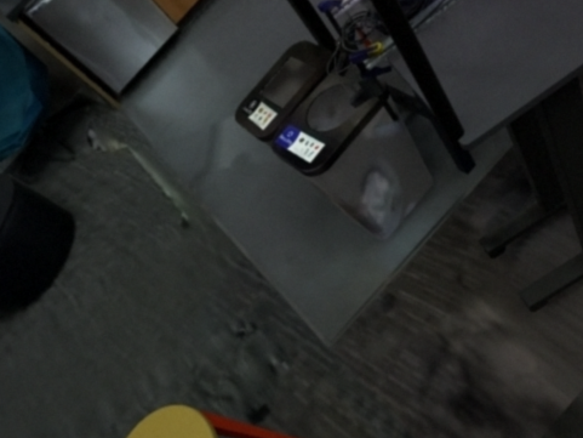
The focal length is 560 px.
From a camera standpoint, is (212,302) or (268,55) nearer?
(212,302)

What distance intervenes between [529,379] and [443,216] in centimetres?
65.7

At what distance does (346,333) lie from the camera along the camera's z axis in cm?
200.6

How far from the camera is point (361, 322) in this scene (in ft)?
6.539

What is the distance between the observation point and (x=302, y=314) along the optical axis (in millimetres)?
2150

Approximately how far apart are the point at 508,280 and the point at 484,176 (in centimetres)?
43.0

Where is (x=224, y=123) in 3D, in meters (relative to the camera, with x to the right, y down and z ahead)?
(-0.366, -0.528, 3.088)

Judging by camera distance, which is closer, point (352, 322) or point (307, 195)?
point (352, 322)

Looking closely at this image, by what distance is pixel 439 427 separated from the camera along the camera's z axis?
1.665 meters

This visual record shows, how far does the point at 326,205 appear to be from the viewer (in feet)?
7.779

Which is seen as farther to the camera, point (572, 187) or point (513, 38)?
point (572, 187)

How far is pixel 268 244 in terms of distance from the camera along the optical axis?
2.444 metres

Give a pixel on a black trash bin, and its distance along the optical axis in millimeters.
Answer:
(257, 109), 2026 millimeters

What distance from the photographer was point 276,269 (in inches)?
92.24

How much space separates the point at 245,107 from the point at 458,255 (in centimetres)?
94.3

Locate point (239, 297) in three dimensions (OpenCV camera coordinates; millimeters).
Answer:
(-221, 336, 2377)

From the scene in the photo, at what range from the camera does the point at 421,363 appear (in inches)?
70.70

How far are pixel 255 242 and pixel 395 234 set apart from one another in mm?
685
